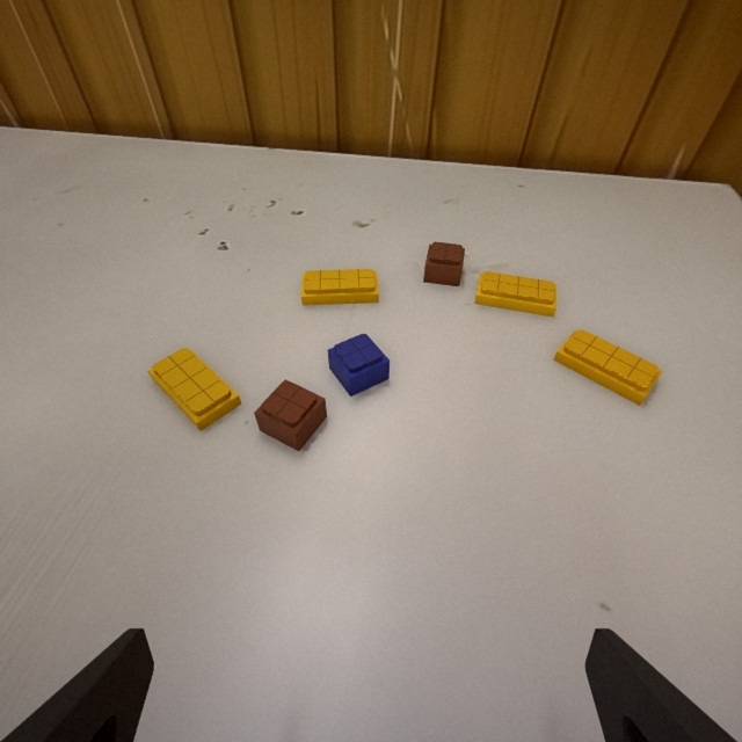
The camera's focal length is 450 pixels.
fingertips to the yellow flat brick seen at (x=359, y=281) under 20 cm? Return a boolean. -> false
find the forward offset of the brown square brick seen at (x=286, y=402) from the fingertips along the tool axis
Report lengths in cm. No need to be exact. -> 18
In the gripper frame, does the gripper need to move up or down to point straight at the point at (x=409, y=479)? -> down
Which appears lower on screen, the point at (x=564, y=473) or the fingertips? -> the fingertips
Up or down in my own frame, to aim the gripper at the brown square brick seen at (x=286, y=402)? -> down
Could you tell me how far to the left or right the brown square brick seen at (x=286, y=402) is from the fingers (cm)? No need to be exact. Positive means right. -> -5
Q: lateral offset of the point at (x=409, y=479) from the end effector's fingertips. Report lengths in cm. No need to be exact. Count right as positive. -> 2
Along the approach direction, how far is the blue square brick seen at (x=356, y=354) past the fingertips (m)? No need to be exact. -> 0.21
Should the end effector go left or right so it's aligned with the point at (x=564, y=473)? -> right
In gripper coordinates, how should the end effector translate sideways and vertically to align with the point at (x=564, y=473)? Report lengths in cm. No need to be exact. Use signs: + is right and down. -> 12, 7
